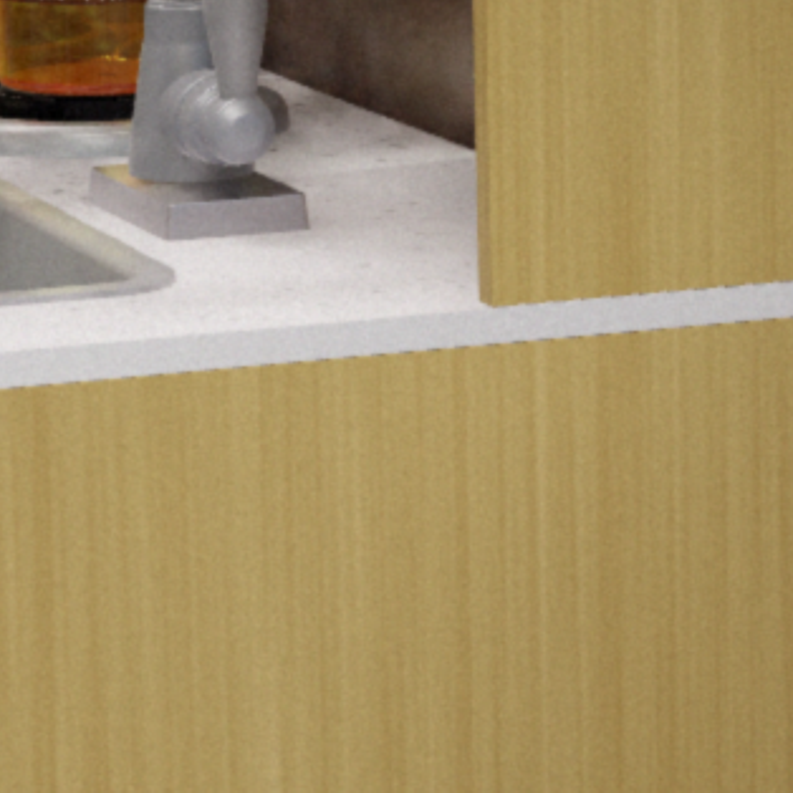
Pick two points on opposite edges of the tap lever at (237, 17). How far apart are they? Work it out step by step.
Actual size ≈ 2.1 cm
Edge pixels: (204, 17), (267, 17)
Apparent size = 267 - 204 = 63 px
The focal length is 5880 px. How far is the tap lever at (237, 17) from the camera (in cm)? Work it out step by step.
Distance from the camera = focal length × actual size / apparent size = 5880 × 2.1 / 63 = 196.0 cm
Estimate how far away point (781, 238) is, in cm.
184.4
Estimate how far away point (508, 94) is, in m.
1.808
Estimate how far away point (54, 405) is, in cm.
178.0
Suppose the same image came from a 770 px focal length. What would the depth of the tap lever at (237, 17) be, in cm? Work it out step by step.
Distance from the camera = focal length × actual size / apparent size = 770 × 2.1 / 63 = 25.7 cm
